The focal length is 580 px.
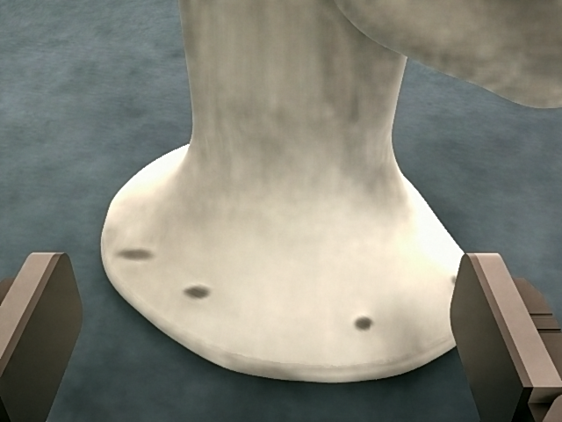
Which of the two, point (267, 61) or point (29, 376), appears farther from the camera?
point (267, 61)

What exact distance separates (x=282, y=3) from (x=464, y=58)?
0.041 metres

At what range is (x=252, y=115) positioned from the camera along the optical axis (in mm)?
150

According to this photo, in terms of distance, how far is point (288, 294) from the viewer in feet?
0.584

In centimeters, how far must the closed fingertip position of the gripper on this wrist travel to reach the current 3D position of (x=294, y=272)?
4.2

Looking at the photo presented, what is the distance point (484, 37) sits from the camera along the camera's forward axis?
9.6 cm

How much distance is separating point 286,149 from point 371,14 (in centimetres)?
5.8

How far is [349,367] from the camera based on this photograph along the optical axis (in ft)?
0.572

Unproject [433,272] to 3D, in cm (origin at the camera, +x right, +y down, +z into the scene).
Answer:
(4.6, 1.9, 17.8)

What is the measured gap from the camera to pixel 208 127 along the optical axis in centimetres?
17.0

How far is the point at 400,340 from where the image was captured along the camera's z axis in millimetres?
173

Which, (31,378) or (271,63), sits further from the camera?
(271,63)

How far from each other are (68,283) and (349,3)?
3.21 inches

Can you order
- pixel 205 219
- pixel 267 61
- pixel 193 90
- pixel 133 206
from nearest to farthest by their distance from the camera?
pixel 267 61 → pixel 193 90 → pixel 205 219 → pixel 133 206

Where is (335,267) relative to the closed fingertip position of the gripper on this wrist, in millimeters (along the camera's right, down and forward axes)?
(20, 4, 38)

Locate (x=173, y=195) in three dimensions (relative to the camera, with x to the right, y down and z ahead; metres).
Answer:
(-0.038, -0.005, 0.205)

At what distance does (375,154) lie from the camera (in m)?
0.164

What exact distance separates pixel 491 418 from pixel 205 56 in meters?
0.104

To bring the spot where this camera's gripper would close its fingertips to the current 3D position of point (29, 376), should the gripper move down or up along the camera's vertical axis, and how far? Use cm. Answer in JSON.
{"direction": "down", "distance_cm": 1.7}

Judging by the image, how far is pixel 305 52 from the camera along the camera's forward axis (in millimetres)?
130

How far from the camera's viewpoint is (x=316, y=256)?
17.4 centimetres

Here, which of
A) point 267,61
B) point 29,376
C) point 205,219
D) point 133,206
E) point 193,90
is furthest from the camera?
point 133,206

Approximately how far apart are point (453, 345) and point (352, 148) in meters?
0.069

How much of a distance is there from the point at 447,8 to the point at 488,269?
53 mm

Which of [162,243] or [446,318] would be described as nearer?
[446,318]

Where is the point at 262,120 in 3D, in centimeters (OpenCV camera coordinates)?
(-0.5, -2.3, 15.0)

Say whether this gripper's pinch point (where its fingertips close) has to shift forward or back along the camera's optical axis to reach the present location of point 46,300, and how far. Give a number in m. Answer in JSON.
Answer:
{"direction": "back", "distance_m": 0.021}
